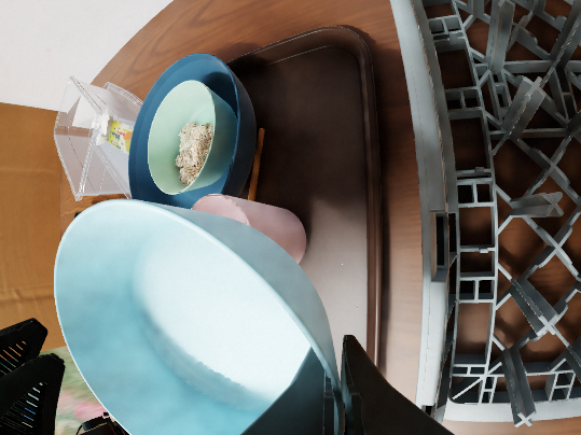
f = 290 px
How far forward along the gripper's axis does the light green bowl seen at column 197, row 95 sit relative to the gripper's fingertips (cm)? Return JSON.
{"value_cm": 23.7}
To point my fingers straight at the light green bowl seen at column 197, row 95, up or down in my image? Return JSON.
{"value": "up"}
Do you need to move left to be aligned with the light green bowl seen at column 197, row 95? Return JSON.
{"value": true}
